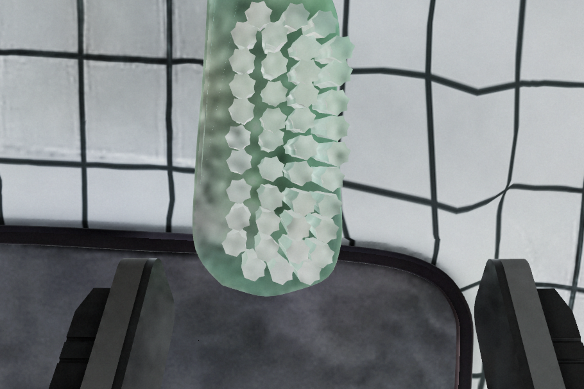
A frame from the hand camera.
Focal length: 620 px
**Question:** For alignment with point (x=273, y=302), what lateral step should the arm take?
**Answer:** Left by 2.4cm

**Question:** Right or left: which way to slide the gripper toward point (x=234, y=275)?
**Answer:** Left

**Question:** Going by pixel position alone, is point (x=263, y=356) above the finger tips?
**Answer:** No

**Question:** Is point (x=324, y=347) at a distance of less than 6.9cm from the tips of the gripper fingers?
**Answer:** No

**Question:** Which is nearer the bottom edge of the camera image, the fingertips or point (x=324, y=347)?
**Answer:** Point (x=324, y=347)

